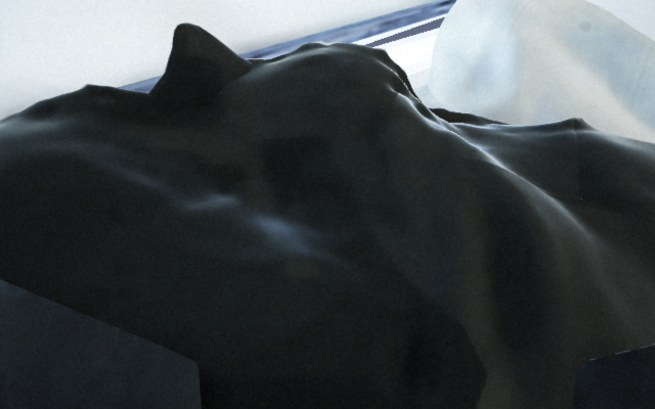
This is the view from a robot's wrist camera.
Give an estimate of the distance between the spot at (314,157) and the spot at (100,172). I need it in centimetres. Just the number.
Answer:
7.7
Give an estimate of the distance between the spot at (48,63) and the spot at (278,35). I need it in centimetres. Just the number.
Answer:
14.4
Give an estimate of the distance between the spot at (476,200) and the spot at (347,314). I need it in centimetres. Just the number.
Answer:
5.7
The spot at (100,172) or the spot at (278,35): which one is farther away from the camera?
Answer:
spot at (278,35)
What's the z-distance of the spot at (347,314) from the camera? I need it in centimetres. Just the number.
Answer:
10.6
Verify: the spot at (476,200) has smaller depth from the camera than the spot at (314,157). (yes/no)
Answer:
yes
